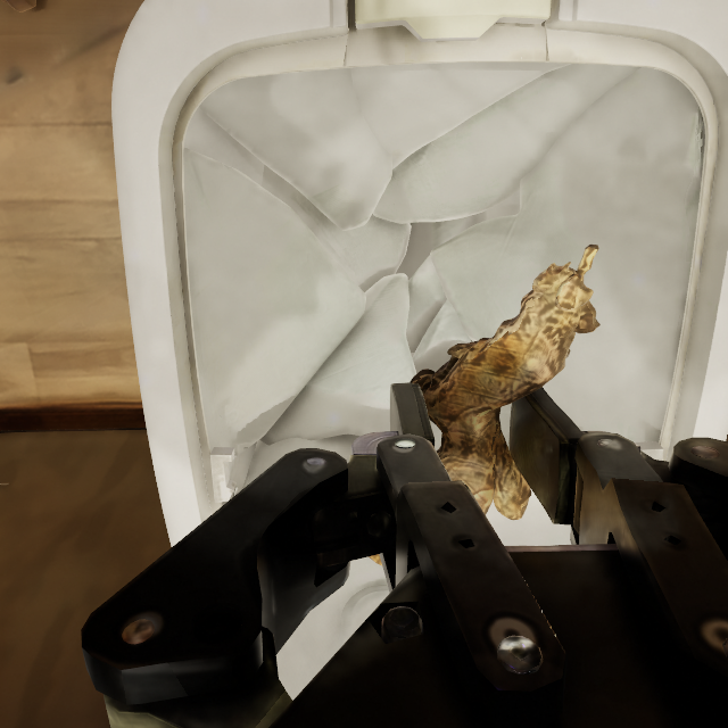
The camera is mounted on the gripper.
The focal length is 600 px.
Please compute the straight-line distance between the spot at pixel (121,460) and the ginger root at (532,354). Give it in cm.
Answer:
Looks like 72.2 cm.
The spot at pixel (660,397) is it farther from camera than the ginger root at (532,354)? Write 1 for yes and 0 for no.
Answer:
1
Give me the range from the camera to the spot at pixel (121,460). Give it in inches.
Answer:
That's 30.1 in.
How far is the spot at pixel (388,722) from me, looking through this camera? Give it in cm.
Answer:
Depth: 6.7 cm.
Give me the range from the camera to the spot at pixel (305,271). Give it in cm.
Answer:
Roughly 49.0 cm from the viewpoint.
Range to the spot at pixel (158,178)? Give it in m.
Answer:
Roughly 0.274 m.
